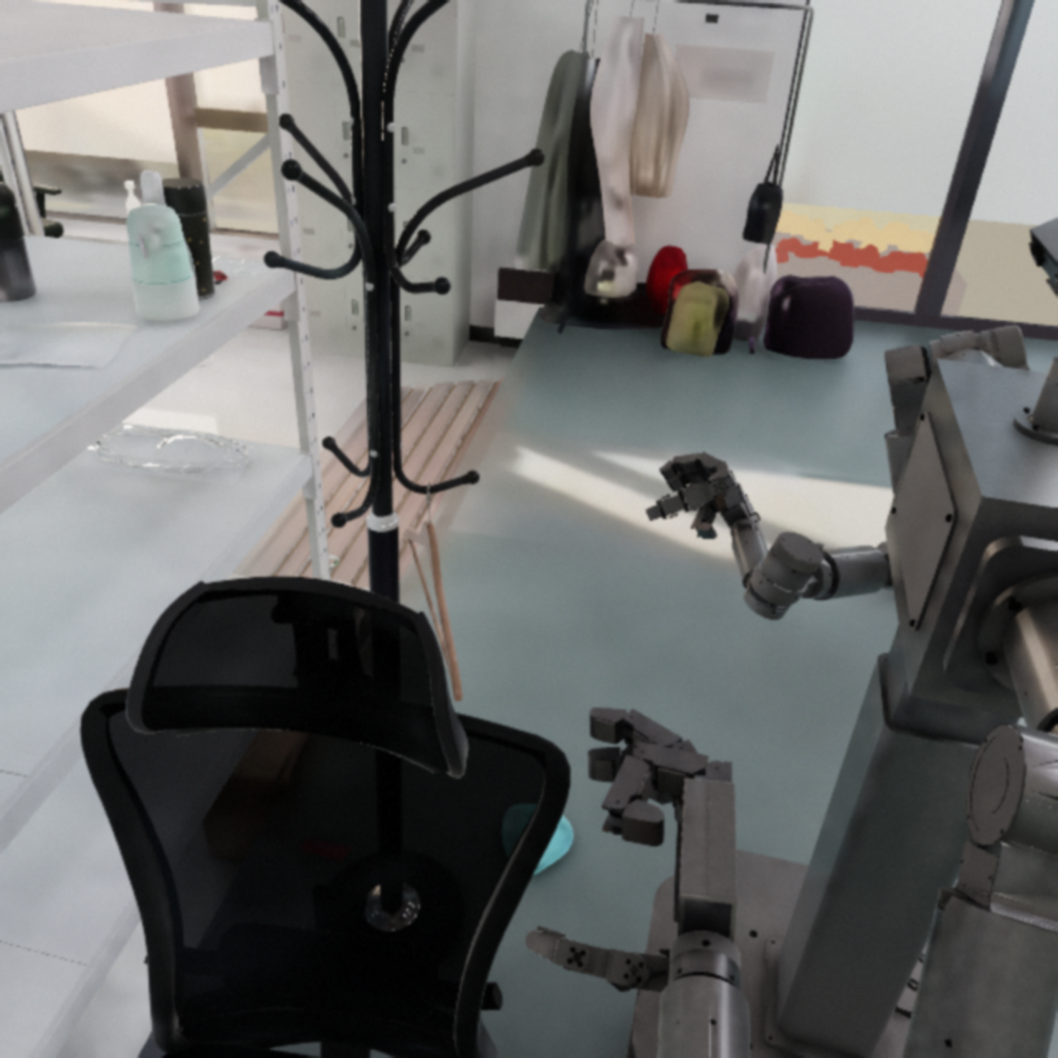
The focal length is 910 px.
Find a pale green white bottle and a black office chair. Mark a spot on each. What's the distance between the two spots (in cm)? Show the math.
Pale green white bottle: pixel (162, 233), depth: about 146.0 cm
Black office chair: pixel (311, 746), depth: about 103.9 cm
Gap across the image: about 79.7 cm
Depth gap = 146.0 - 103.9 = 42.1 cm
Total distance = sqrt(gap across the image^2 + depth gap^2) = sqrt(79.7^2 + 42.1^2) = 90.1 cm
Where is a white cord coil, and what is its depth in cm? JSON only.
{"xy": [133, 450], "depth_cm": 198.0}
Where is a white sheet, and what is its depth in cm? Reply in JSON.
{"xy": [81, 336], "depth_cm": 145.2}
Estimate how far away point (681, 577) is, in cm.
301.9
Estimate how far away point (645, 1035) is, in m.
1.345
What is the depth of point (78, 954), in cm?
148.4
